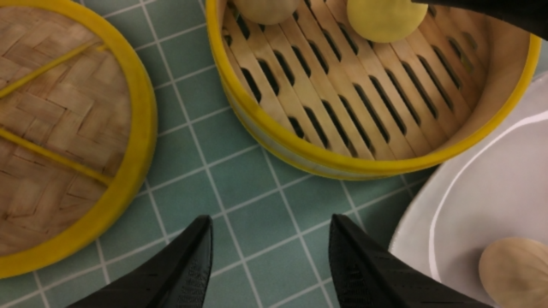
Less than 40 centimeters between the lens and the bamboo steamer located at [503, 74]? yes
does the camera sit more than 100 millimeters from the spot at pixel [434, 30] yes
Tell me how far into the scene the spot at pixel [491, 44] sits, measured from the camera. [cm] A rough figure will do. 22 centimeters
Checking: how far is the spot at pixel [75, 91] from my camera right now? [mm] 205 millimeters
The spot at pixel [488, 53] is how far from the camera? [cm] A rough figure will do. 22 centimeters
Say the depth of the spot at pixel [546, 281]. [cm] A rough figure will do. 17 centimeters
